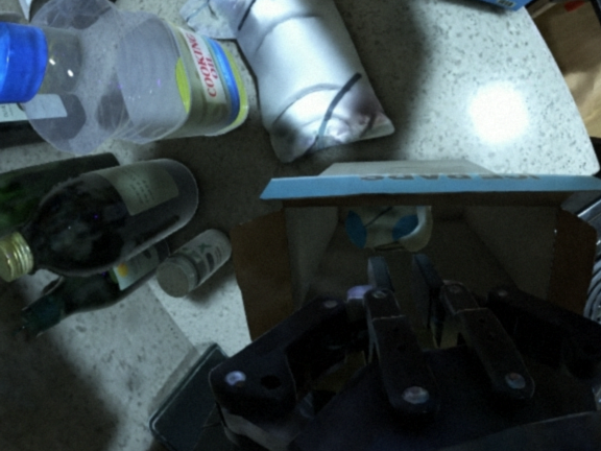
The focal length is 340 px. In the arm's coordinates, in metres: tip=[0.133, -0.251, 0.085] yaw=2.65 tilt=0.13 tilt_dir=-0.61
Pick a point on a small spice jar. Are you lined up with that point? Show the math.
Small spice jar: at (206, 251)
Going straight down, the gripper lands at: (394, 250)
Gap right in the image ≈ -0.190 m
Gap up in the image ≈ -0.053 m
Image right, in the arm's axes = (cos(yaw), sin(yaw)) = (cos(2.65), sin(2.65)) = (-0.882, 0.472)
Image up, in the arm's axes = (-sin(yaw), cos(yaw)) = (-0.472, -0.882)
Move = gap right × image right + gap up × image up = -0.190 × (-0.882, 0.472) + (-0.053) × (-0.472, -0.882) = (0.193, -0.043) m
New position = tip + move = (0.133, -0.251) + (0.193, -0.043) = (0.326, -0.294) m
Distance to move = √(0.193² + (-0.043)²) = 0.198 m
Lined up (within 0.02 m)? 0.198 ≥ 0.02, so no
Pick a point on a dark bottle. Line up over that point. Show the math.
Dark bottle: at (149, 210)
Going straight down, the gripper lands at: (394, 250)
Gap right in the image ≈ -0.221 m
Gap up in the image ≈ 0.004 m
Image right, in the arm's axes = (cos(yaw), sin(yaw)) = (cos(2.65), sin(2.65)) = (-0.882, 0.472)
Image up, in the arm's axes = (-sin(yaw), cos(yaw)) = (-0.472, -0.882)
Move = gap right × image right + gap up × image up = -0.221 × (-0.882, 0.472) + 0.004 × (-0.472, -0.882) = (0.193, -0.108) m
New position = tip + move = (0.133, -0.251) + (0.193, -0.108) = (0.326, -0.359) m
Distance to move = √(0.193² + (-0.108)²) = 0.221 m
Lined up before the move (within 0.02 m)? 0.221 ≥ 0.02, so no
